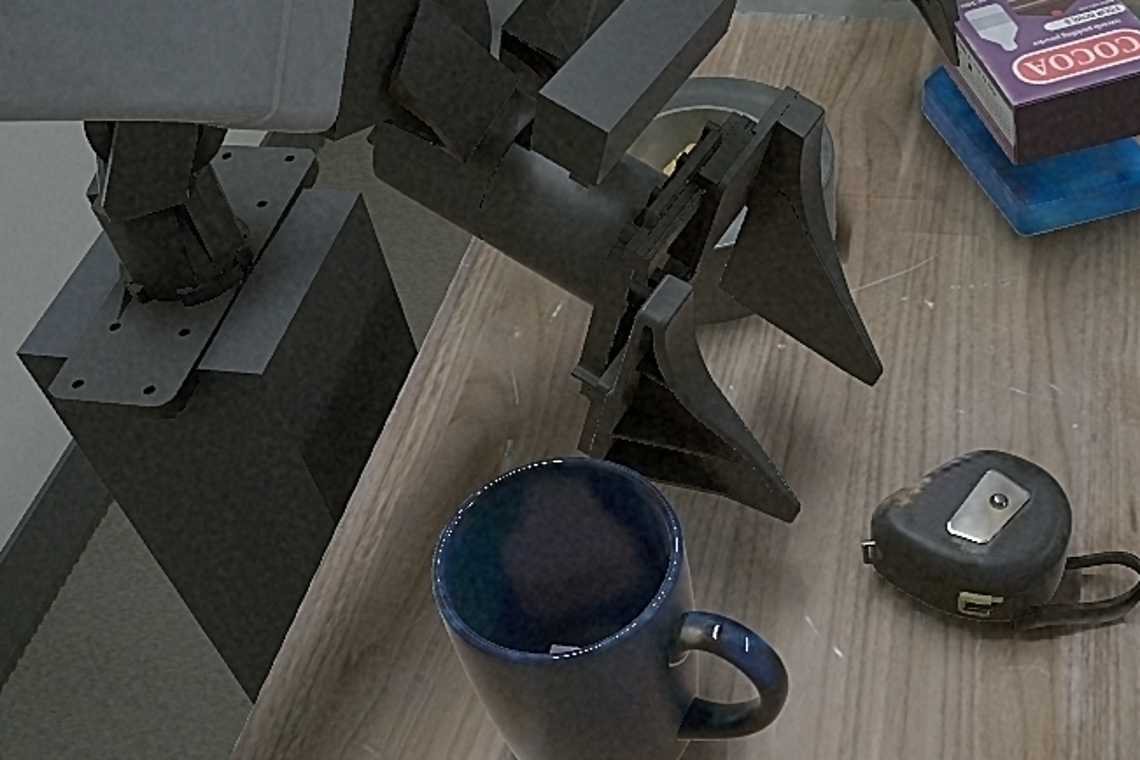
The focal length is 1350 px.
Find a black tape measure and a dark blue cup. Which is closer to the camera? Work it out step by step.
Black tape measure: at (1009, 547), depth ≈ 49.7 cm
Dark blue cup: at (599, 717), depth ≈ 43.1 cm
Depths: 43.1 < 49.7
Closer to the camera: dark blue cup
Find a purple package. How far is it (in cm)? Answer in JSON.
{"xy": [1041, 60], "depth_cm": 59.4}
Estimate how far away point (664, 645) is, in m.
0.43
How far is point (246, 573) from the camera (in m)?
0.82
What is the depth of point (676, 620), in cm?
42.8
